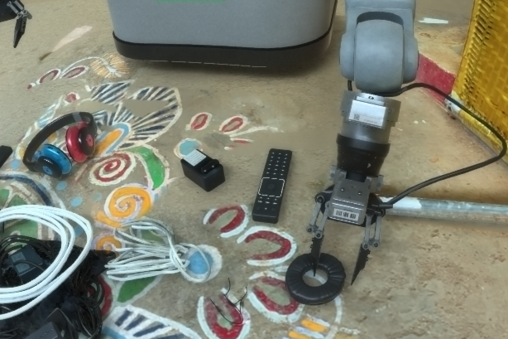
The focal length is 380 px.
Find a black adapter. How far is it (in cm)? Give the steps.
Position in the image: (203, 167)
Edges: (185, 156), (221, 183)
Span in the image = sqrt((221 - 185)^2 + (183 - 156)^2) = 45 px
Real span ≈ 8.1 cm
Depth = focal length * real span / span in the image = 380 * 8.1 / 45 = 68.4 cm
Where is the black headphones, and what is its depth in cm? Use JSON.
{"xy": [48, 157], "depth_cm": 63.3}
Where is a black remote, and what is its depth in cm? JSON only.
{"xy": [271, 212], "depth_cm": 59.7}
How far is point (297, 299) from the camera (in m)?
0.50
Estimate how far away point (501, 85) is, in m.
0.64
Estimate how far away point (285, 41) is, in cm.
79.7
